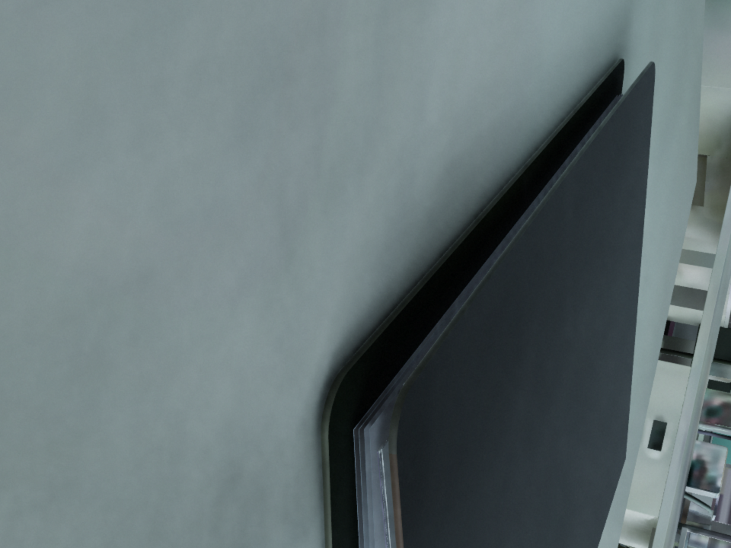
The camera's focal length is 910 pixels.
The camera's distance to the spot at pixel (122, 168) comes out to 11.5 centimetres.
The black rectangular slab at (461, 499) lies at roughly 21.9 centimetres from the camera.
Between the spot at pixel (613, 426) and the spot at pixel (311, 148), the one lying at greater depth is the spot at pixel (613, 426).
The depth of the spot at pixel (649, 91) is 43.0 centimetres.
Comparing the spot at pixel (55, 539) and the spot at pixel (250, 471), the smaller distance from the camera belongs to the spot at pixel (55, 539).
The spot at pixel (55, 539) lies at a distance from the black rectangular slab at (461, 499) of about 12.3 centimetres.
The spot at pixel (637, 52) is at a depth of 49.5 centimetres.
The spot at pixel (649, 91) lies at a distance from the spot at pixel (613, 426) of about 16.7 centimetres.
